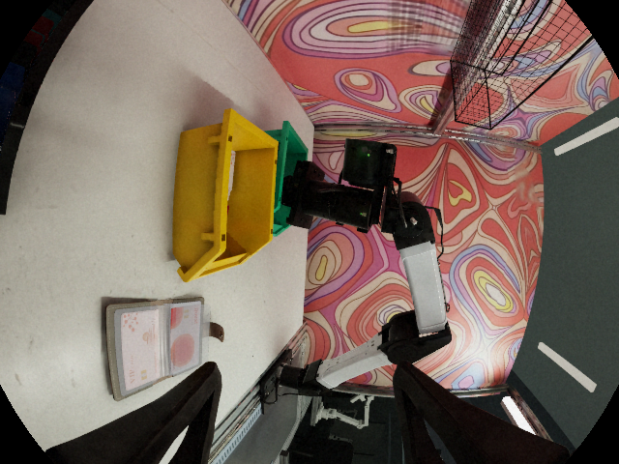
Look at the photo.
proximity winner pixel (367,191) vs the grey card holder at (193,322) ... the grey card holder at (193,322)
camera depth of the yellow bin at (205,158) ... 221 millimetres
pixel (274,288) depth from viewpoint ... 541 millimetres
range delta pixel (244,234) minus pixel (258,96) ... -66 millimetres
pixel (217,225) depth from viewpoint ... 209 millimetres
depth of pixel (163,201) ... 224 millimetres
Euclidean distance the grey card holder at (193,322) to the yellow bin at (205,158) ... 193 millimetres
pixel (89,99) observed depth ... 114 millimetres
